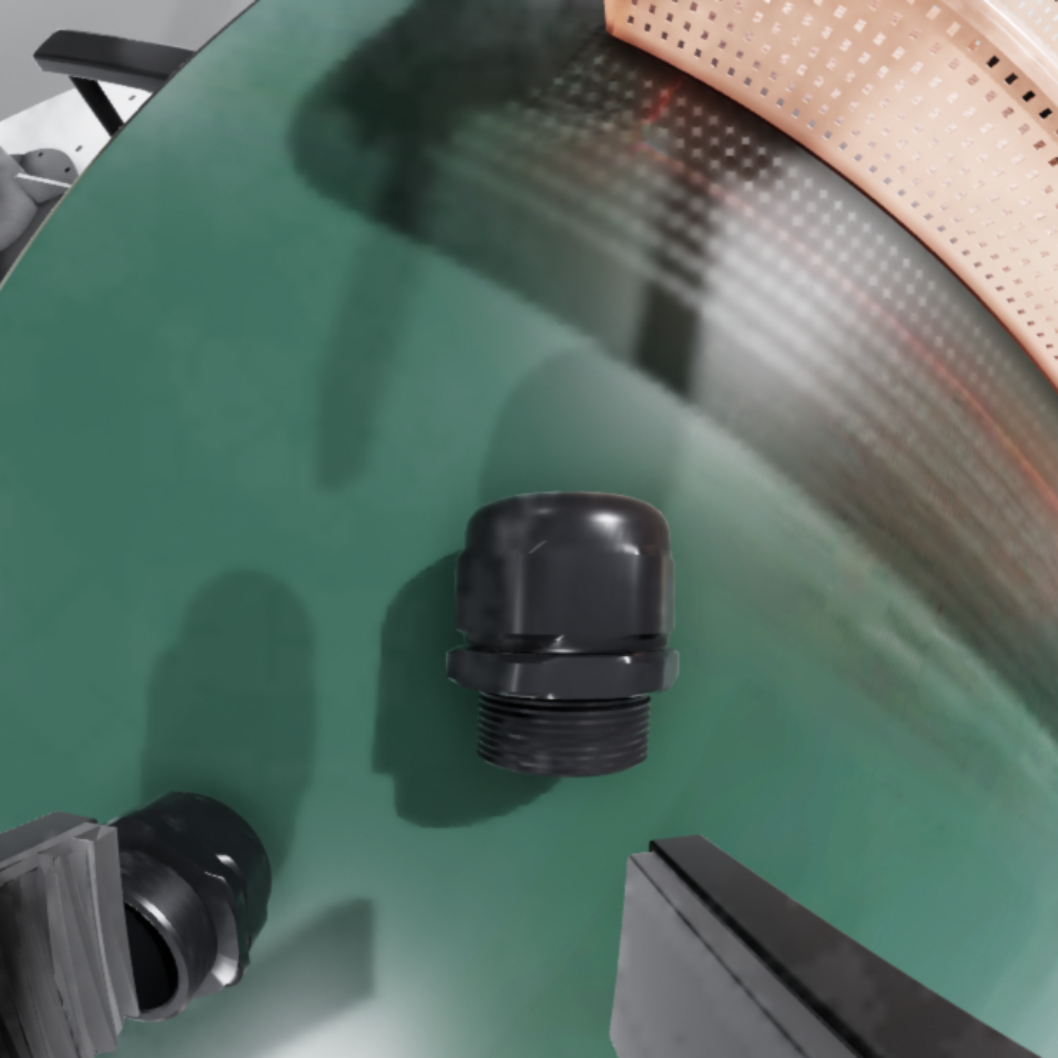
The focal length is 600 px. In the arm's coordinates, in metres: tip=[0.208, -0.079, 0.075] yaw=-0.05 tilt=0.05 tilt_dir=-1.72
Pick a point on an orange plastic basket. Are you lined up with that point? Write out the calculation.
Orange plastic basket: at (1030, 263)
Spot straight below the gripper: (402, 786)
Error right in the image ≈ 0.183 m
Error up in the image ≈ 0.136 m
Image right, in the arm's axes = (cos(yaw), sin(yaw)) = (cos(-0.05), sin(-0.05)) = (0.999, -0.050)
Image up, in the arm's axes = (-sin(yaw), cos(yaw)) = (0.050, 0.999)
Move = error right × image right + error up × image up = 0.183 × (0.999, -0.050) + 0.136 × (0.050, 0.999) = (0.190, 0.127) m
New position = tip + move = (0.208, -0.079) + (0.190, 0.127) = (0.398, 0.048) m
Distance to move = √(0.190² + 0.127²) = 0.229 m
Lined up (within 0.02 m)? 0.229 ≥ 0.02, so no
